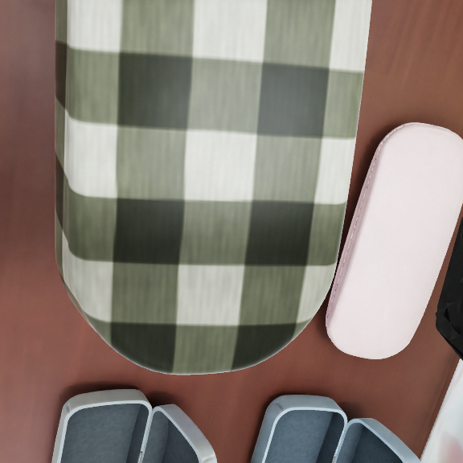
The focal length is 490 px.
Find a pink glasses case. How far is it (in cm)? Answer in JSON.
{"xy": [400, 245], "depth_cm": 30.8}
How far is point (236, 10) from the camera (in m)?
0.088
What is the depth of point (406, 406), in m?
0.401
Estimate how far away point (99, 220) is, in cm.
9.3
